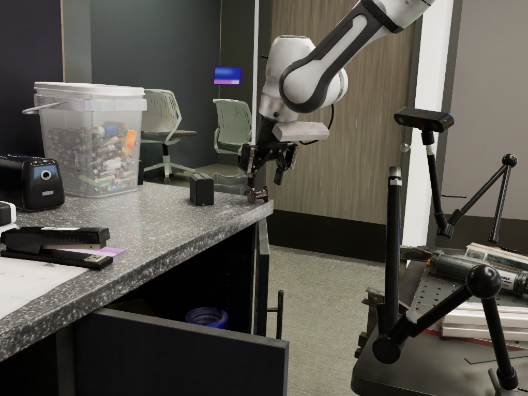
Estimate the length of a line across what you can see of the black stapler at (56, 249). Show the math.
Physical size ≈ 5.6 cm
Endpoints: (56, 264), (57, 227)
Apparent size = √((57 - 56)² + (264 - 227)²) = 37 px
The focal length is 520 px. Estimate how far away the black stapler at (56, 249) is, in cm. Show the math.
Depth = focal length × physical size / apparent size = 520 × 5.6 / 37 = 78.7 cm
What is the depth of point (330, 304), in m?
2.744
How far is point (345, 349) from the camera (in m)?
2.285
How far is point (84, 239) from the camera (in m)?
0.756
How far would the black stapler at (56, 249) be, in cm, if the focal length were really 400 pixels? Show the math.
Depth = focal length × physical size / apparent size = 400 × 5.6 / 37 = 60.5 cm
